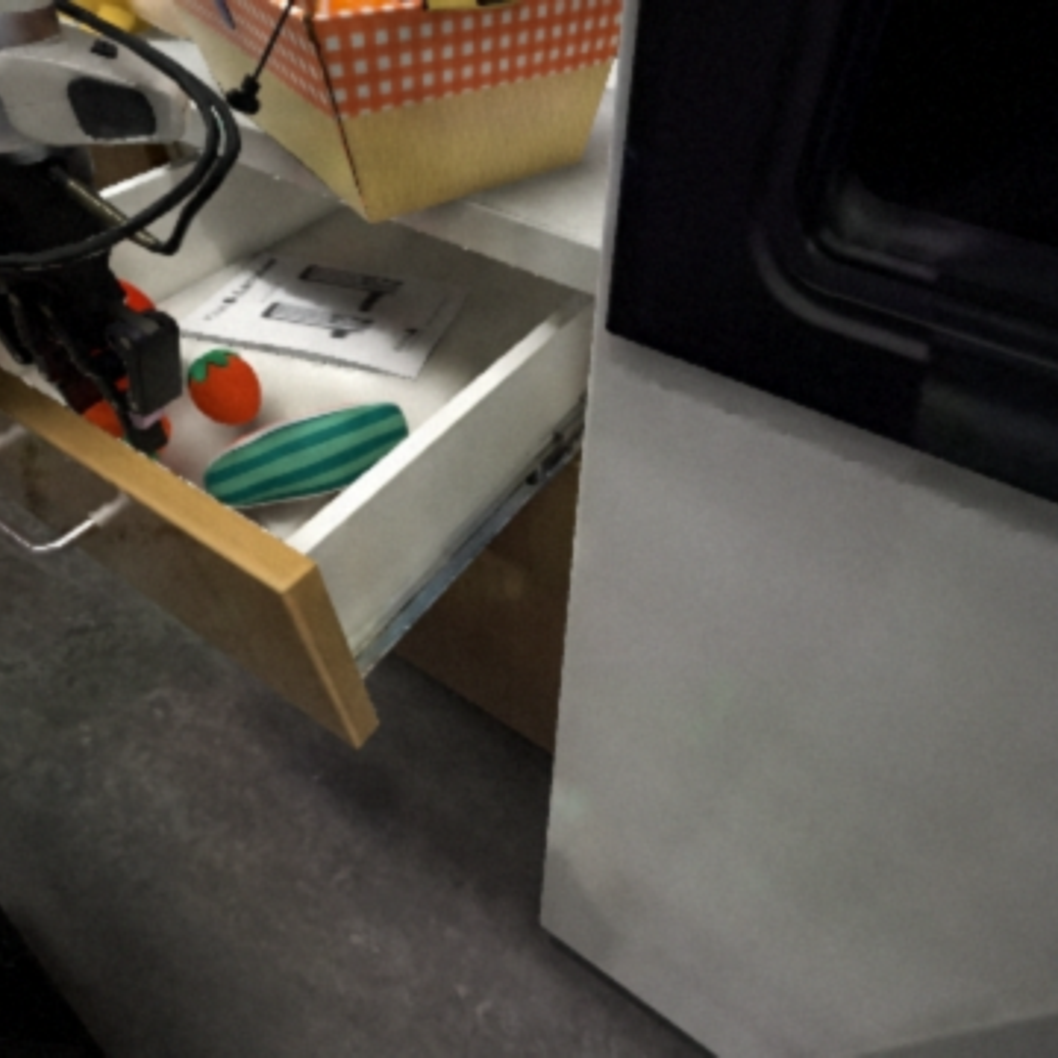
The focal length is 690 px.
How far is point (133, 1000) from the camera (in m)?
0.869
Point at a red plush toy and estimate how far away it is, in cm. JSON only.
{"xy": [218, 374], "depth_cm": 46.1}
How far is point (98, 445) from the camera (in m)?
0.310
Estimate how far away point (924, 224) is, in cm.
16.5
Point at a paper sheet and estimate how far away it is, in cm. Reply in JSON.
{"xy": [377, 304], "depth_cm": 60.1}
